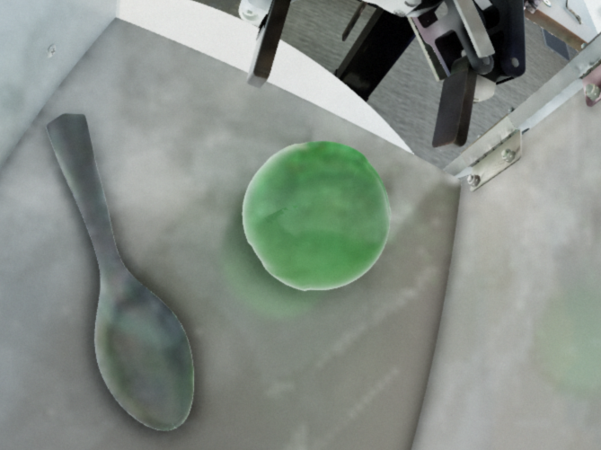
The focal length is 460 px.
[INFO] point-to-point distance the grey utensil at (137, 349)–the round green toy at (344, 217): 10.1 cm
[INFO] the round green toy at (344, 217) grasp width: 6.0 cm
[INFO] the grey utensil range from camera: 17.9 cm
